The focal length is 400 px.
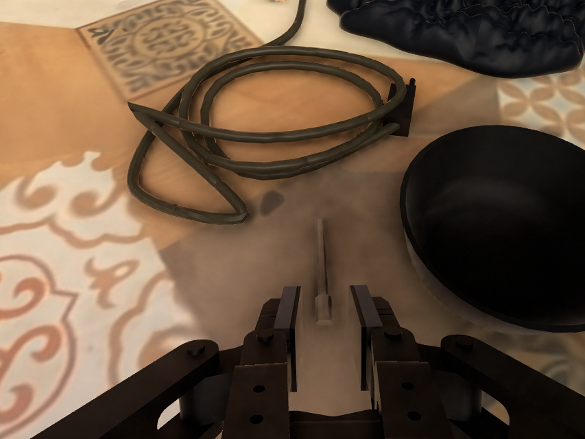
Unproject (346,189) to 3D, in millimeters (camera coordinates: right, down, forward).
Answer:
(31, -17, 225)

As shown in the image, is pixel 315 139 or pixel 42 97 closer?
pixel 315 139

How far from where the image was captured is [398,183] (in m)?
0.225

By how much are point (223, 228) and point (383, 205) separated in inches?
3.45

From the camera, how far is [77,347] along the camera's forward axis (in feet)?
0.608

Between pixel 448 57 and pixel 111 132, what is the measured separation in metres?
0.236

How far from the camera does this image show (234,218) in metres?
0.205

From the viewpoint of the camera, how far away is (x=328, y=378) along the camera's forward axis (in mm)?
170

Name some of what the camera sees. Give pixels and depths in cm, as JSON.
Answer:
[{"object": "thin brown rod", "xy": [324, 318], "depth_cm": 17.7}, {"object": "black bowl", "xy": [584, 236], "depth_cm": 18.0}, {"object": "coiled cord", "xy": [399, 123], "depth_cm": 23.6}]

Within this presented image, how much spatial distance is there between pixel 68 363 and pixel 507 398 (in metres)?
0.176

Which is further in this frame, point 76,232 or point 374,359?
point 76,232

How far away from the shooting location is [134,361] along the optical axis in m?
0.180

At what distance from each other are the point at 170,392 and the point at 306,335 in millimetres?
94

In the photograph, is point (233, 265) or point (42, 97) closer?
point (233, 265)

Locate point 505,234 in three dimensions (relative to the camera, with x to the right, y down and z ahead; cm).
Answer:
(10.9, 0.8, 19.8)

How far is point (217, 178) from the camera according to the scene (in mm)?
215

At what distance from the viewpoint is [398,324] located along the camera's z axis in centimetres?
12.9

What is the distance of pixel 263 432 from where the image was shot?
7.2cm
